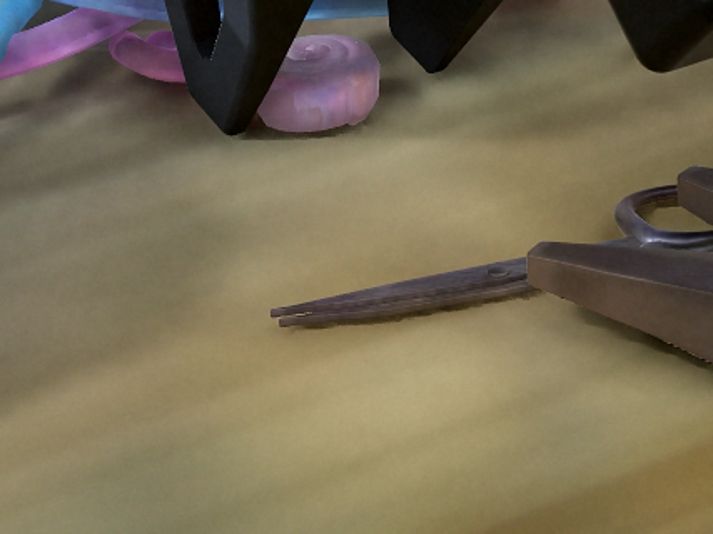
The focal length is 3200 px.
Roughly how much farther back than pixel (702, 10) is pixel (107, 10) in cm? Roughly is fine. Just the number.
=> 14
Roughly how much farther back than pixel (605, 264) is pixel (301, 124) in cm? Roughly is fine. Just the number.
=> 9
Roughly how much farther back than pixel (533, 256) is pixel (209, 7) in cm? Roughly is fine. Just the number.
=> 8
distance from camera to pixel (667, 19) in cm? Roughly is fine. Just the number.
=> 44
Can you measure pixel (605, 264) to pixel (209, 7) in cm? Roughly is fine. Just the number.
=> 12
Distance, pixel (107, 10) to pixel (702, 10) in cm? Roughly is fine. Just the number.
=> 17
Distance of pixel (667, 19) relative to pixel (533, 256) in cm? Roughly is fine. Just the number.
=> 5
